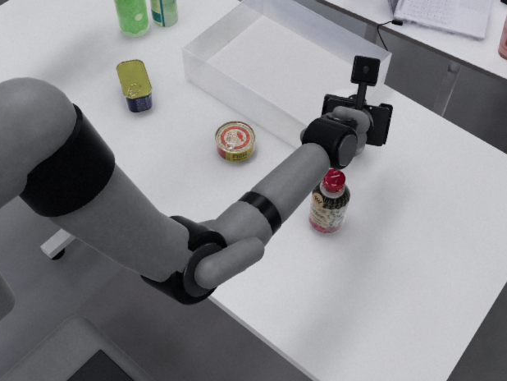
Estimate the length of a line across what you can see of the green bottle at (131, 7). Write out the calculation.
True span: about 6.4 cm
Opposite edges: (115, 10), (146, 5)
Span in pixels = sqrt((146 - 115)^2 + (10 - 5)^2) = 31 px
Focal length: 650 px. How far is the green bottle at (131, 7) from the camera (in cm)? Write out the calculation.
Distance from the camera = focal length * true span / span in pixels = 650 * 6.4 / 31 = 134.2 cm
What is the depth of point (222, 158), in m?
1.228
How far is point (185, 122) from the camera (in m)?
1.274
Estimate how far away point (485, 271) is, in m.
1.116
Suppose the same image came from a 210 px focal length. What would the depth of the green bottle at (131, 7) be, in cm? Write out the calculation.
Distance from the camera = focal length * true span / span in pixels = 210 * 6.4 / 31 = 43.4 cm
